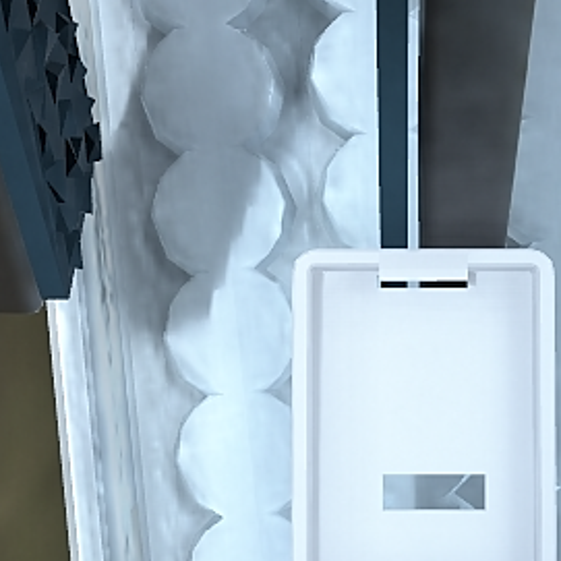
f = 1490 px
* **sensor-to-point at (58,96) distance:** 114 mm.
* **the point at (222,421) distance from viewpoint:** 141 mm.
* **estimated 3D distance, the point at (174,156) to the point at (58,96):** 33 mm.
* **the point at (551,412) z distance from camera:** 104 mm.
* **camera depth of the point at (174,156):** 146 mm.
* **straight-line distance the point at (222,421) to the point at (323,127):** 30 mm.
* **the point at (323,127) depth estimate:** 146 mm.
